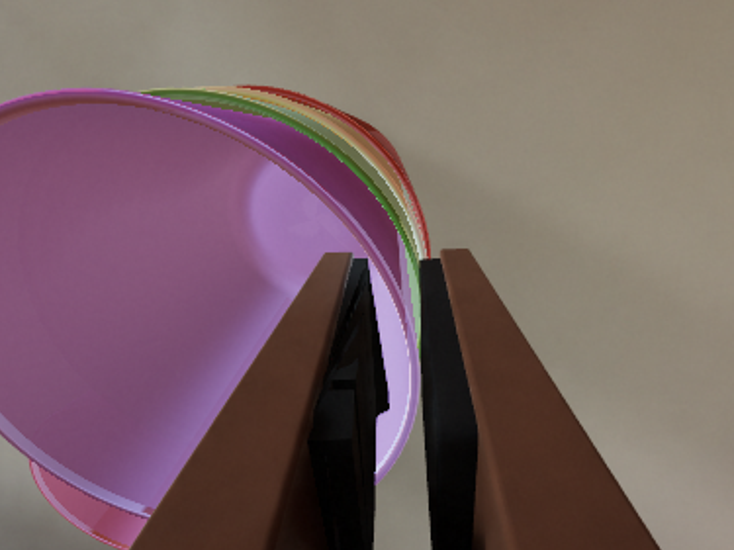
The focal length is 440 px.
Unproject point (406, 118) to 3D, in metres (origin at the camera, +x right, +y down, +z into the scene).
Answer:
(0.017, -0.058, 0.173)

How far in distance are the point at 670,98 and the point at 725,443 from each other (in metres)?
0.176

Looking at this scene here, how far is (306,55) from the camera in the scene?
0.562 ft

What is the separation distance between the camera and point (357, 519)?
0.035 metres

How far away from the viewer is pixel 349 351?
0.042 meters

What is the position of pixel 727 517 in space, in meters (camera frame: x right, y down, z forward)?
(0.209, 0.141, 0.224)

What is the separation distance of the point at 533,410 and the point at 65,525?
0.386 m

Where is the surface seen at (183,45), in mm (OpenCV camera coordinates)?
(-65, -81, 178)

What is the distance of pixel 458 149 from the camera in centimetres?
17.4

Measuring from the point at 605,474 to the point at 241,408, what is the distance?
2.6 cm

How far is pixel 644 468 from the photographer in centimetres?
21.9

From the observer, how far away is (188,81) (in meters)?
0.182

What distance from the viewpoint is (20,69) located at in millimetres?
191

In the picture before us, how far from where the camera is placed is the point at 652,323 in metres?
0.188

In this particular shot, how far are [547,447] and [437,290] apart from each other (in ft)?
0.088

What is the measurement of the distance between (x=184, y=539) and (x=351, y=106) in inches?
6.68

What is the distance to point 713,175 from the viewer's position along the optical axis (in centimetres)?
16.2

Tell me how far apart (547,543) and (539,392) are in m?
0.013
